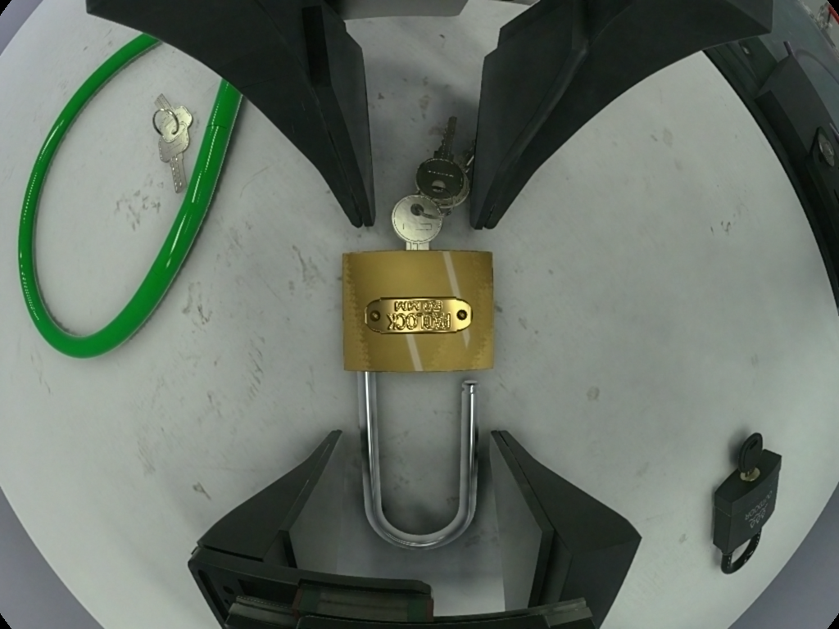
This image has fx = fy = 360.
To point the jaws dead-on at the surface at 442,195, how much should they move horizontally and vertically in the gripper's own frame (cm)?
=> 0.8cm right / 11.2cm up
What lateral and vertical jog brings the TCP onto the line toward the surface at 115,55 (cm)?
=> 20.1cm left / 23.5cm up
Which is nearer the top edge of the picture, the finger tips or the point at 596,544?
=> the finger tips
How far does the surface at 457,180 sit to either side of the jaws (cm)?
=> 1.5cm right
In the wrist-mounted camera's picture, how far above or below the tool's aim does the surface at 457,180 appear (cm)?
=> 11.9cm up
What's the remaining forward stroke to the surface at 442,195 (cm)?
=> 0.8cm
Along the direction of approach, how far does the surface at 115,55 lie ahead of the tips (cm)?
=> 0.9cm
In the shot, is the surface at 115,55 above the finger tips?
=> yes
